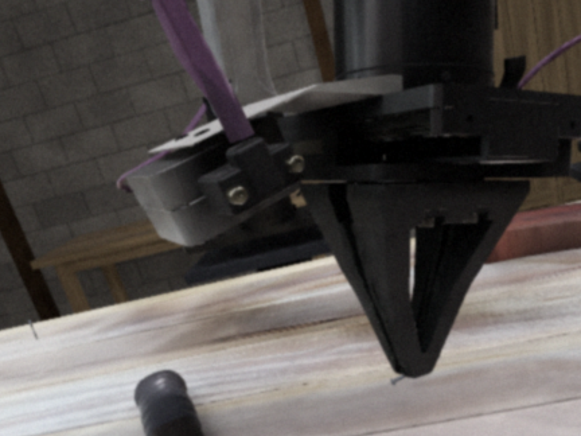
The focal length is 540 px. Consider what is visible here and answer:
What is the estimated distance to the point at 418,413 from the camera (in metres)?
0.254

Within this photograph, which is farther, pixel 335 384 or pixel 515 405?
pixel 335 384

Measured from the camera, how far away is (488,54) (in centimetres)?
18.0

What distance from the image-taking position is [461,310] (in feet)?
1.137

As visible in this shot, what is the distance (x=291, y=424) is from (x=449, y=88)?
0.202 meters

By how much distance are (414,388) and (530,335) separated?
76mm

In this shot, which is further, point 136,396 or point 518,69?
point 136,396

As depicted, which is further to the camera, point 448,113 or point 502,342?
point 502,342

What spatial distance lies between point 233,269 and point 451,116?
497 millimetres

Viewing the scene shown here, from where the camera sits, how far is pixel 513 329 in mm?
304

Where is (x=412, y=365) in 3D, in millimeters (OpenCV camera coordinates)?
(46, 56, 197)

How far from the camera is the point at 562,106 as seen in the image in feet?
0.530

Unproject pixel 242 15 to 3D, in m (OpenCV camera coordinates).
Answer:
(-0.039, -0.172, 0.479)

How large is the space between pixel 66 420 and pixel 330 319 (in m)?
0.187

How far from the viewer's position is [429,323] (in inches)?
8.01

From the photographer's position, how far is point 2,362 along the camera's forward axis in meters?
0.514

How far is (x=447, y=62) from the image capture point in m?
0.170
